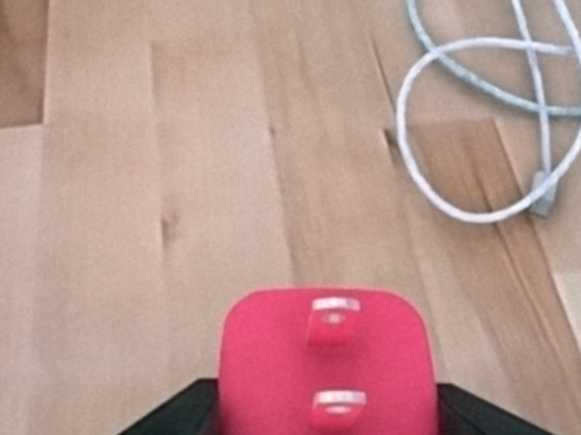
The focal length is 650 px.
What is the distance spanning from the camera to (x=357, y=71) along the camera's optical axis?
28.4 centimetres

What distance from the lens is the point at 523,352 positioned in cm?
22.2

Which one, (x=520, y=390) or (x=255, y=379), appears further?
(x=520, y=390)

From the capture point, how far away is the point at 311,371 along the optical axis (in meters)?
0.10

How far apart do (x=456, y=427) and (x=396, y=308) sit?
0.072ft

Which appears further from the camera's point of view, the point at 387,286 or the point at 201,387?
the point at 387,286

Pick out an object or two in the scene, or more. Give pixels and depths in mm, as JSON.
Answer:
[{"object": "pink usb charger plug", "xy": [333, 383], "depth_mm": 99}]

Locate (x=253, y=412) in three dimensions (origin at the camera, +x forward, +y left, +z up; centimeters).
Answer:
(9.6, 0.6, -2.9)

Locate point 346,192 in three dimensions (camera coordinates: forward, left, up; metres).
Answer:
(0.252, -0.021, 0.010)

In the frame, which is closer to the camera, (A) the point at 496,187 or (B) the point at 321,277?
(B) the point at 321,277

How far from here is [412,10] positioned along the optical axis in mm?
299

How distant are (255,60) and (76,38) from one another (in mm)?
81

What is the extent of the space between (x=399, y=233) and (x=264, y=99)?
0.08m

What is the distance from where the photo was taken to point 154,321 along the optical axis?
0.22 metres

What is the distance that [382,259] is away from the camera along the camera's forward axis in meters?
0.24

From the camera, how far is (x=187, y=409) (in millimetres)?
88

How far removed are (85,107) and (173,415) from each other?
0.686 ft

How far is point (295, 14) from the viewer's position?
0.985 ft
